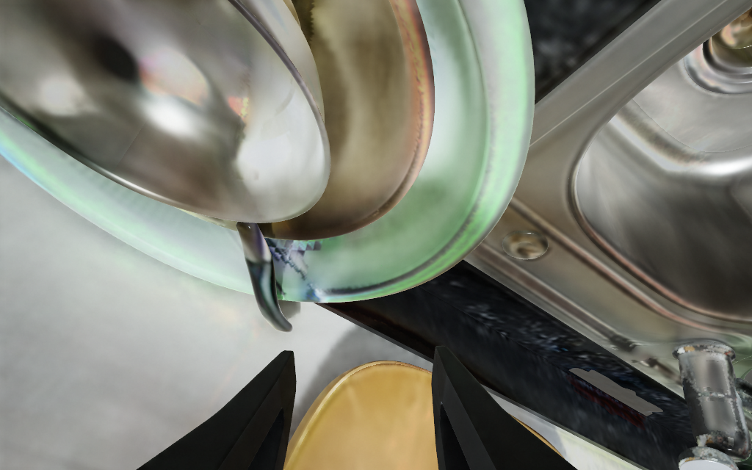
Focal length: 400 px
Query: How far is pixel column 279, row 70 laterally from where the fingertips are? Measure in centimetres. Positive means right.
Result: -4.4
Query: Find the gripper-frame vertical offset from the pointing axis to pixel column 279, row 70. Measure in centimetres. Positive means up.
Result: 6.8
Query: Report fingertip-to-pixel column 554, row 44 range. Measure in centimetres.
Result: 18.3
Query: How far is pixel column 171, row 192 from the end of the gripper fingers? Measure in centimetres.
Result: 16.6
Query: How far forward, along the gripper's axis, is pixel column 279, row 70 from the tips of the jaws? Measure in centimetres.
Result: 11.9
